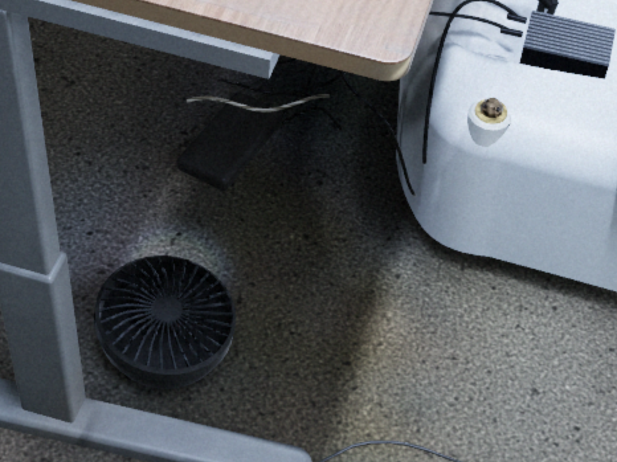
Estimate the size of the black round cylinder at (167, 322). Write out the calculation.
Real size ≈ 21.2 cm
Edge pixels: (115, 270), (213, 368)
Apparent size = √((213 - 115)² + (368 - 270)²) = 139 px
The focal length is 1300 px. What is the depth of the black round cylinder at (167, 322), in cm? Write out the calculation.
Distance from the camera = focal length × real size / apparent size = 1300 × 21.2 / 139 = 198.3 cm
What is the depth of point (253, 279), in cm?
207.1
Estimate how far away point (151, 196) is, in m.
2.155
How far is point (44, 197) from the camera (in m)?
1.486
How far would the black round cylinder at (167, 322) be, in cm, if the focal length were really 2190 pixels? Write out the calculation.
Distance from the camera = focal length × real size / apparent size = 2190 × 21.2 / 139 = 334.0 cm
